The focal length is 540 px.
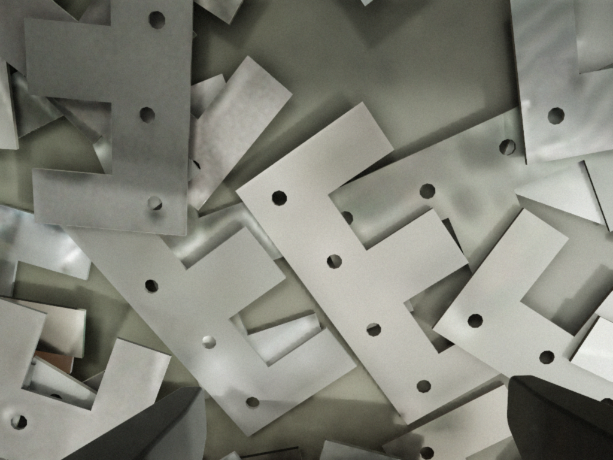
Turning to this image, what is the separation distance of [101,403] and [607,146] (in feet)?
0.572

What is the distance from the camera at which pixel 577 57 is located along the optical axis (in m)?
0.158

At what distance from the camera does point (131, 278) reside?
0.598ft

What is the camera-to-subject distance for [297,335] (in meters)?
0.188

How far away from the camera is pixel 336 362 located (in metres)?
0.187

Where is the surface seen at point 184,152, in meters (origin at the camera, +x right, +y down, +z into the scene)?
(-0.038, -0.024, 0.168)

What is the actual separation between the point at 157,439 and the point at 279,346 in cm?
11.2

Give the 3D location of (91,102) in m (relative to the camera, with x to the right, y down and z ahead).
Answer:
(-0.067, -0.039, 0.168)

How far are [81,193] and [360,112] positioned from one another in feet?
0.299

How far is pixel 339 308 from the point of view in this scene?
18.2 centimetres

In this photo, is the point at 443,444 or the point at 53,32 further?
the point at 443,444

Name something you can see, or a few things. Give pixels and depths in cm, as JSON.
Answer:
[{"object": "grey hinge leaf", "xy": [117, 53], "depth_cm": 16.0}, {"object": "bracket", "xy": [302, 226], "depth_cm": 17.6}]

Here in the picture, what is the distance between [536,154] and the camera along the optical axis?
0.163 meters

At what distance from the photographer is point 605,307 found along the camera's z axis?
0.176 metres

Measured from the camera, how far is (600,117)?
161mm

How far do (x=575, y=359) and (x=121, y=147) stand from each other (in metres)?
0.160
